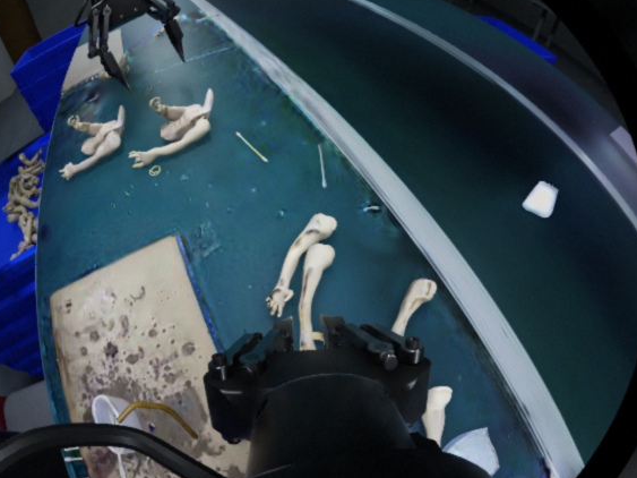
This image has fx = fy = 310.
the conveyor belt at pixel column 409, row 144 side relative to gripper (left/right):
Right.
the spot at pixel column 588, row 307 side relative to gripper (left/right):
Right.
the spot at pixel column 537, row 223 side relative to gripper (left/right):
Right.
the spot at pixel column 439, row 225 side relative to gripper (left/right):
Right.
Image-frame vertical shift to point the gripper at the conveyor belt at pixel column 409, row 144:
Up.
TCP approach distance the spot at pixel column 588, row 307:
11 millimetres.
